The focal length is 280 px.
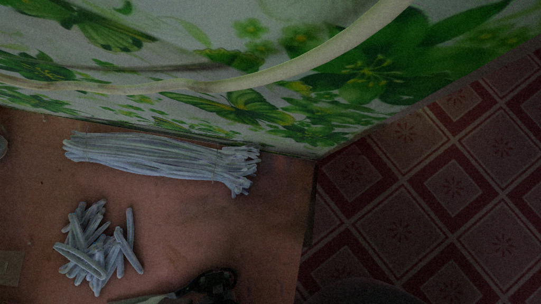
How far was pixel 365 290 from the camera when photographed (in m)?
0.732

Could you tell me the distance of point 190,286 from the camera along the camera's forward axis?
1.541 feet

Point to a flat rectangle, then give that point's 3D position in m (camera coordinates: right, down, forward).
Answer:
(15, 256), at (-0.423, 0.174, 0.469)

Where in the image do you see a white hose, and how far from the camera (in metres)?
(303, 64), 0.126 metres

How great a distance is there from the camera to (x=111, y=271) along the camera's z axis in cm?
47.1

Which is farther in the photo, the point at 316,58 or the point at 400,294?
the point at 400,294

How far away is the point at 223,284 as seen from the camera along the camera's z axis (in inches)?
14.14

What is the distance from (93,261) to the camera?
451 millimetres

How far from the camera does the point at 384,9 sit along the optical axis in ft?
0.278

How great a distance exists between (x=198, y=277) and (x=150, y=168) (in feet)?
0.655

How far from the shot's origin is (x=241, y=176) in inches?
18.12

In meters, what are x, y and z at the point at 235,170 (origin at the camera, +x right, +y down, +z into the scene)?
(-0.056, 0.029, 0.456)

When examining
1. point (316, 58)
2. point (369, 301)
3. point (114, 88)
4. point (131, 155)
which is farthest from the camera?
point (369, 301)

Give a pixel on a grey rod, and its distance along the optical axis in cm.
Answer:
(93, 210), 48.1 cm

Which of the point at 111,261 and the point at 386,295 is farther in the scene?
the point at 386,295

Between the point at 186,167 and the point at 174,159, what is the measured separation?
23 millimetres

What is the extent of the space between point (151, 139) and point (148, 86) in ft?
0.928

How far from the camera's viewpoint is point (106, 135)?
47.3cm

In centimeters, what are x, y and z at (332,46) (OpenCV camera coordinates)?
(2.4, -4.1, 11.0)

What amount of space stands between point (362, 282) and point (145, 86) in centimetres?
79.3
